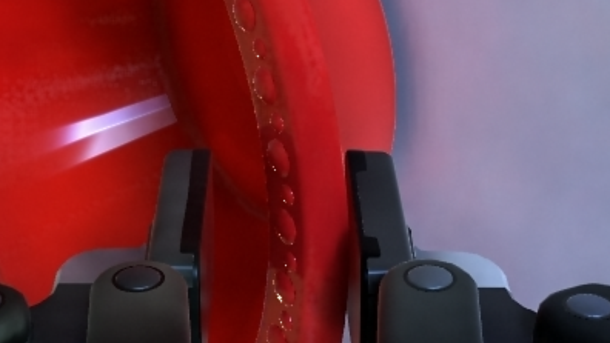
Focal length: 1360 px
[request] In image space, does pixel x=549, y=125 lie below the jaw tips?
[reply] no
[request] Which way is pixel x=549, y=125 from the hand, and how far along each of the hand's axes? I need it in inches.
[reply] right: 1.7, up: 0.3 and forward: 0.4
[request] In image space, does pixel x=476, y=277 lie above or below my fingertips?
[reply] below
